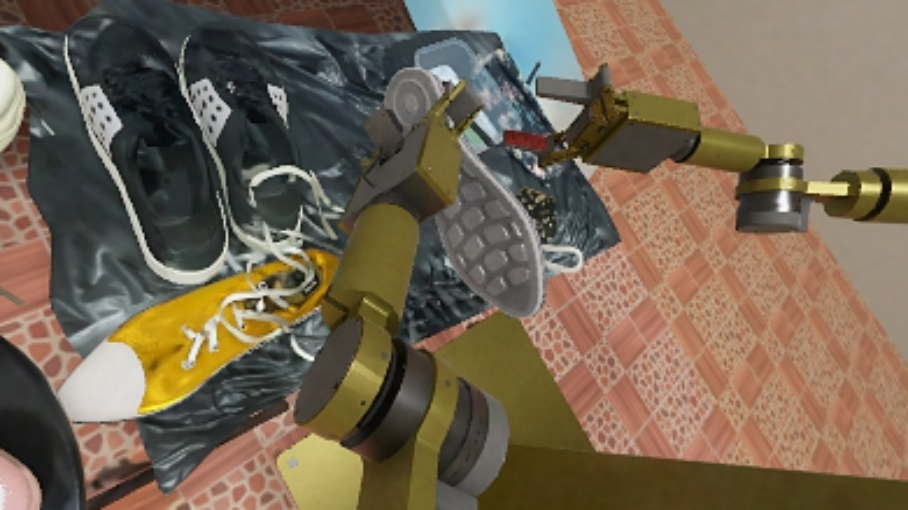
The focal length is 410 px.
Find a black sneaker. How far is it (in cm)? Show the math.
Location: (140, 89)
Opposite edges: (97, 14), (208, 279)
Size in the image = √((208 − 97)² + (279 − 14)²) = 287 px
Actual size ≈ 32.7 cm
Distance from the camera = focal length × actual size ÷ size in the image = 410 × 32.7 ÷ 287 = 46.7 cm
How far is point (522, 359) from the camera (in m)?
0.77
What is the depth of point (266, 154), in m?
0.52
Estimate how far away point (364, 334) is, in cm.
19.5
